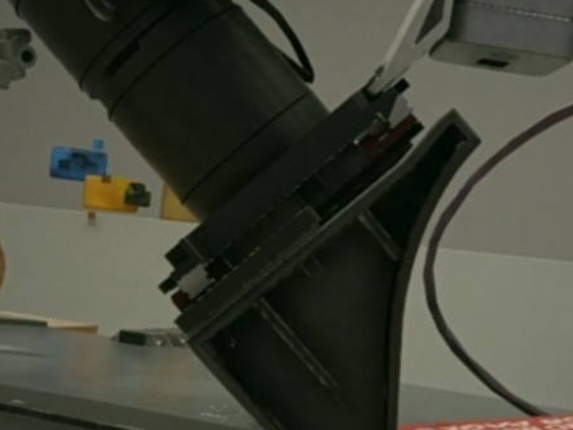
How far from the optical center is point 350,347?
334 millimetres

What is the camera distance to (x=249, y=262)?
0.31 metres

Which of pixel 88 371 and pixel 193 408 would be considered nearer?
pixel 193 408

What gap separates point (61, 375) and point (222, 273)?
0.57 m

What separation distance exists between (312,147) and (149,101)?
53 millimetres

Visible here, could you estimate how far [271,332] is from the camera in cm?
33.3

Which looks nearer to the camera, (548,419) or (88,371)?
(548,419)

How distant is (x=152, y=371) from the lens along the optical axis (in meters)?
0.97

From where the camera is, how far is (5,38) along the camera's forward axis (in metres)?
1.35

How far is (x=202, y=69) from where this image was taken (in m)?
0.35

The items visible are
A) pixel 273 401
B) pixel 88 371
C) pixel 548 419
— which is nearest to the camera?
pixel 273 401

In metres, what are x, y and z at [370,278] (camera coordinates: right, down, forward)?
(0.025, 0.019, 0.334)

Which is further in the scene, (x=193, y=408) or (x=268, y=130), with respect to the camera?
(x=193, y=408)

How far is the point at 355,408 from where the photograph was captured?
1.095 feet

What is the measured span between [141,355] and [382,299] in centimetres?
77.5

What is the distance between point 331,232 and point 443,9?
81 millimetres

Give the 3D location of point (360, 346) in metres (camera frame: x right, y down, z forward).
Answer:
(0.022, 0.039, 0.334)

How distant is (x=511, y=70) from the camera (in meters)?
0.38

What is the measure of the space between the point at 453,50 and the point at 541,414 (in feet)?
1.14

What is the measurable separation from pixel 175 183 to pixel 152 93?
0.100 feet

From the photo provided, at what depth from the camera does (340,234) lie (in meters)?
0.33

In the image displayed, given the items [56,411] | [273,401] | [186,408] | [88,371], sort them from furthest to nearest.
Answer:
[88,371]
[186,408]
[56,411]
[273,401]

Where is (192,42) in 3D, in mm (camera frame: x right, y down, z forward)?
(-29, -53, 347)
